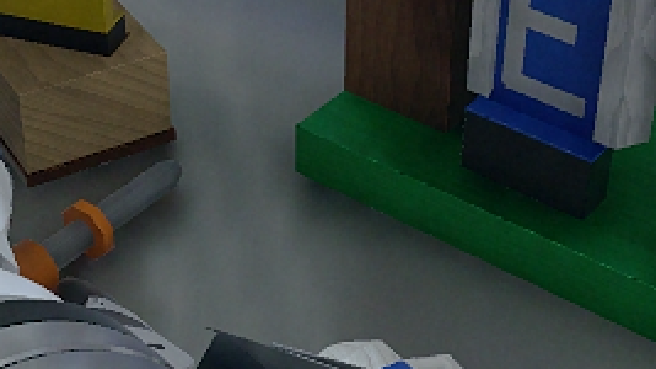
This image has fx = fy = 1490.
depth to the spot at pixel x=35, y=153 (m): 0.404
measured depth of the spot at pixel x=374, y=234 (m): 0.395
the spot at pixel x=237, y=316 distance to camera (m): 0.369
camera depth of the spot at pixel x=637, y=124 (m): 0.358
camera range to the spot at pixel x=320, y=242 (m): 0.392
